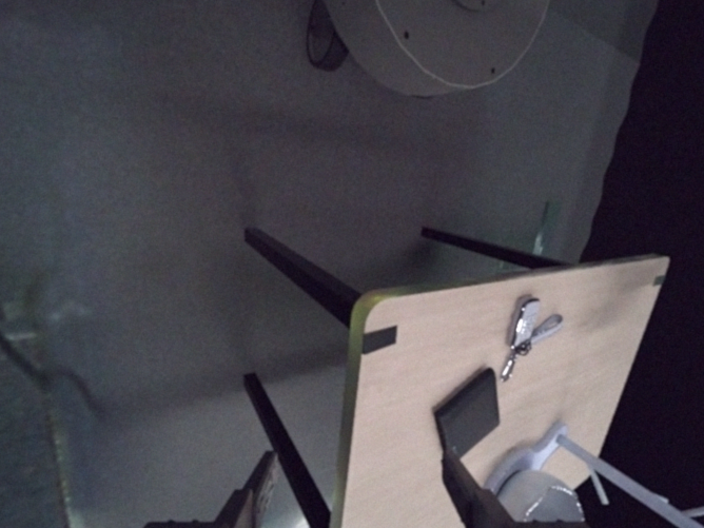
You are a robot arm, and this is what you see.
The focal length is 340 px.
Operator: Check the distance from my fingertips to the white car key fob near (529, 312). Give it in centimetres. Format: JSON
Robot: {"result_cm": 35.2}
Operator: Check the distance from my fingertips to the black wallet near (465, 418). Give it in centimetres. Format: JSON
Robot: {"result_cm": 30.0}
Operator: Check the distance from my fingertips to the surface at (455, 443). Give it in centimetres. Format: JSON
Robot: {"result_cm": 31.3}
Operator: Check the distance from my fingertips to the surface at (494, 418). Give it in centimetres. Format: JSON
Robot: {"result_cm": 36.9}
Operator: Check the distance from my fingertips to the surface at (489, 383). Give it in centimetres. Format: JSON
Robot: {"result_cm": 31.2}
